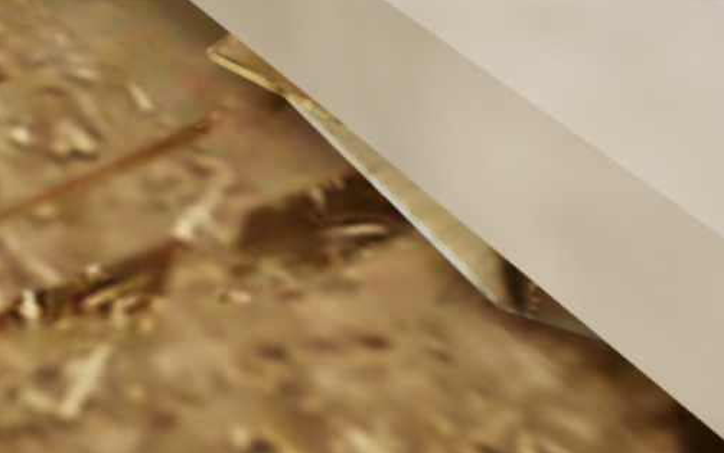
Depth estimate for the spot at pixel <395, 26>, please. 141 millimetres
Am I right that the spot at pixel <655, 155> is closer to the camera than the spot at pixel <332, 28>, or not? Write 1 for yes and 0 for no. 1
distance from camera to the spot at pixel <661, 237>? 116 millimetres
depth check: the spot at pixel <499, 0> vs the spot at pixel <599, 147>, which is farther The spot at pixel <499, 0>
